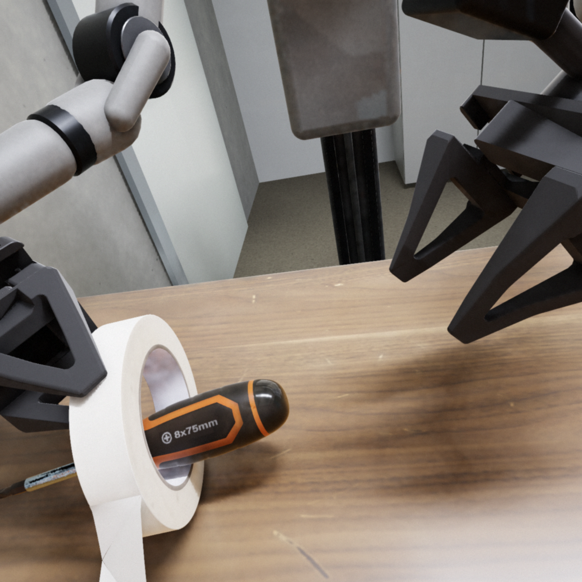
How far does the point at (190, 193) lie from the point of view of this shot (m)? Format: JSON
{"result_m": 1.682}
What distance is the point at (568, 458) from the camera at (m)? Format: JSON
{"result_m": 0.235}
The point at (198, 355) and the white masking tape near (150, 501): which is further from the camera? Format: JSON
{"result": "point at (198, 355)"}
